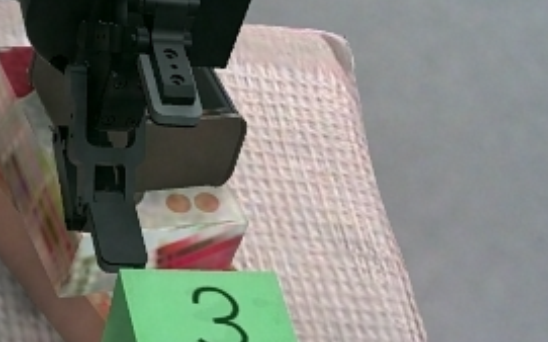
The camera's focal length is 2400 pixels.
Which one is less deep in the scene, pixel (371, 138) or pixel (187, 92)?
[A] pixel (371, 138)
[B] pixel (187, 92)
[B] pixel (187, 92)
Verify: pixel (92, 43) has smaller depth from the camera than pixel (45, 166).
[A] Yes
[B] No
[A] Yes
What's the camera depth reading for pixel (207, 227)?
[A] 0.62 m
[B] 1.30 m
[C] 0.29 m
[D] 0.14 m
[B] 1.30 m
between pixel (100, 251) and pixel (460, 272) which is further from camera
[A] pixel (100, 251)
[B] pixel (460, 272)
[B] pixel (460, 272)
Checking: how far is pixel (371, 138) from pixel (187, 92)?
[A] 1.04 m
[B] 0.64 m
[C] 1.68 m
[D] 2.72 m
[C] 1.68 m
Find the real distance, not the image one, between pixel (207, 227) and pixel (100, 251).
[A] 0.05 m
[B] 0.10 m
[C] 0.23 m
[C] 0.23 m
